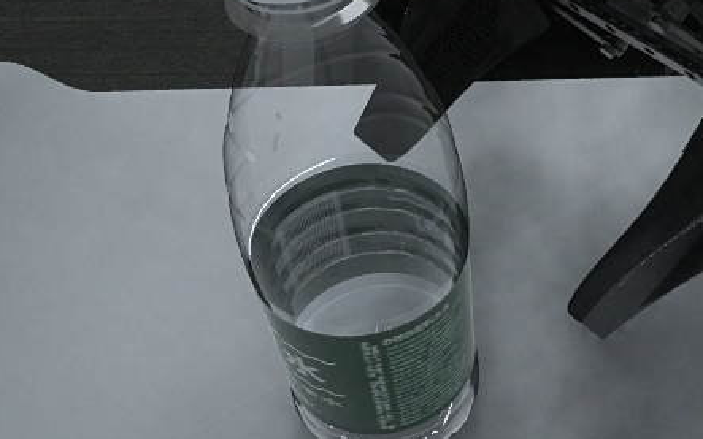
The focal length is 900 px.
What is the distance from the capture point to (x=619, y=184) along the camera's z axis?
1.146 feet

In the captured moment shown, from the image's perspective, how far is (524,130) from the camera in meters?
0.38

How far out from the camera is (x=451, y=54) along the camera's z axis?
11.61 inches

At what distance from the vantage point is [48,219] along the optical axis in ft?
1.25

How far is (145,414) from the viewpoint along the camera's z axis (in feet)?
1.02

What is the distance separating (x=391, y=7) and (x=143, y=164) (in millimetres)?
416

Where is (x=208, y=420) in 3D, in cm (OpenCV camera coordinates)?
(-4.8, 6.8, 30.5)

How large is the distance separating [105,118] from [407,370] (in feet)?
0.78

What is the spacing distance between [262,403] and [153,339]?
52mm

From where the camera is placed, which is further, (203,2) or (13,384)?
(203,2)

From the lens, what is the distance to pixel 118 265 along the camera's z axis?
357 mm

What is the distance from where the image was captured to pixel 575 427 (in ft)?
0.93

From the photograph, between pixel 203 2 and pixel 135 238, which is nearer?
pixel 135 238

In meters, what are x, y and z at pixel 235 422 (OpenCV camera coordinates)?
(-0.039, 0.068, 0.303)

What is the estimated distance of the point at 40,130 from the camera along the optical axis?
16.48 inches

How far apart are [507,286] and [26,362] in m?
0.18
